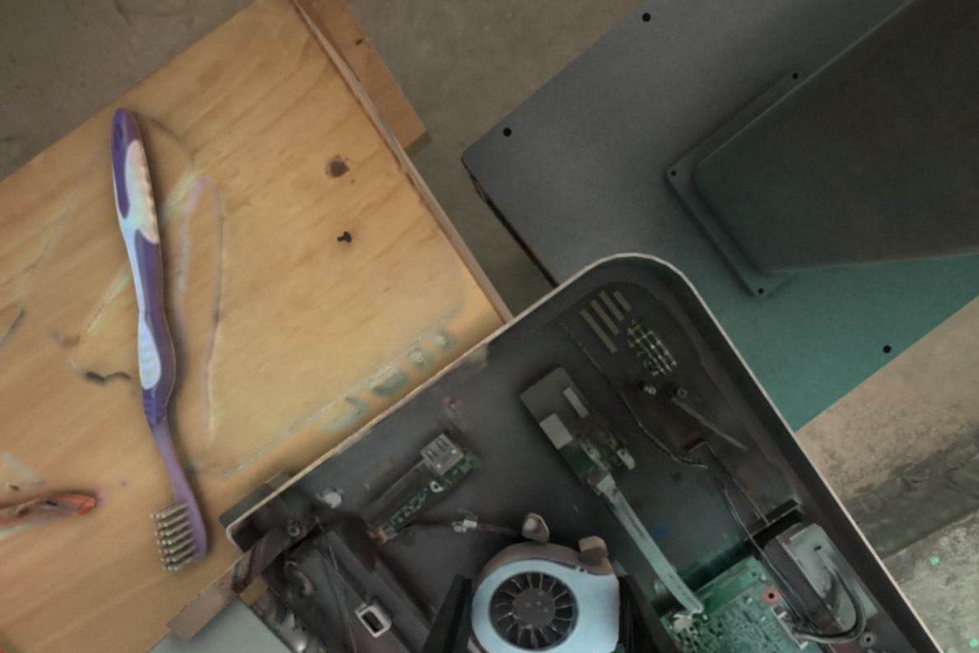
* **Up/down to aim the fingers at the reddish cord at column 60, row 503 (camera frame):** up
* **sideways offset of the reddish cord at column 60, row 503 from fingertips:** left: 21 centimeters
